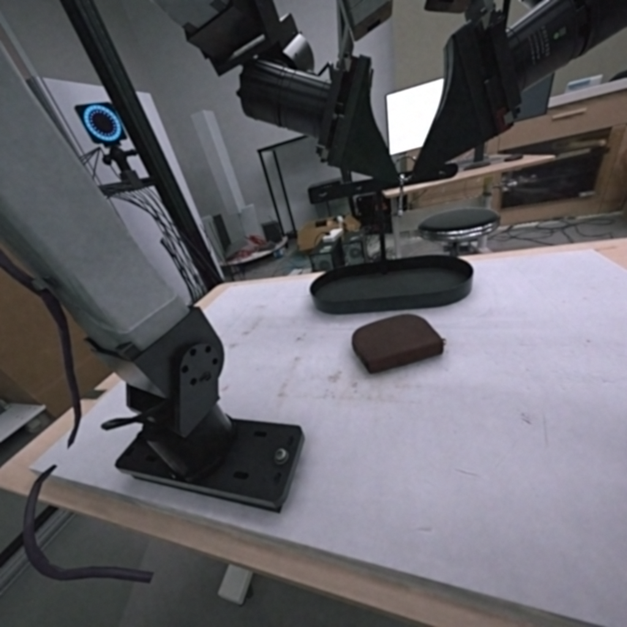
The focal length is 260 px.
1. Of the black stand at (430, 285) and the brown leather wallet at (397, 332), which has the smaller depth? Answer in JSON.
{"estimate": "brown leather wallet"}
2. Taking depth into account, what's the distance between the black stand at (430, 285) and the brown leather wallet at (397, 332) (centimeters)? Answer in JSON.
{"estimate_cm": 18.2}
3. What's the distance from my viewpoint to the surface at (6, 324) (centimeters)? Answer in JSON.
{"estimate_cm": 127.5}
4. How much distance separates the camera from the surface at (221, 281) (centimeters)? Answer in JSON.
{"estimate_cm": 148.9}
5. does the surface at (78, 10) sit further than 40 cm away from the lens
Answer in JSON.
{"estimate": true}
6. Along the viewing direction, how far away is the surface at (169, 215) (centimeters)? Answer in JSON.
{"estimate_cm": 130.6}
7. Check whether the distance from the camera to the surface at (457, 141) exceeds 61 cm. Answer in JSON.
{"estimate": false}
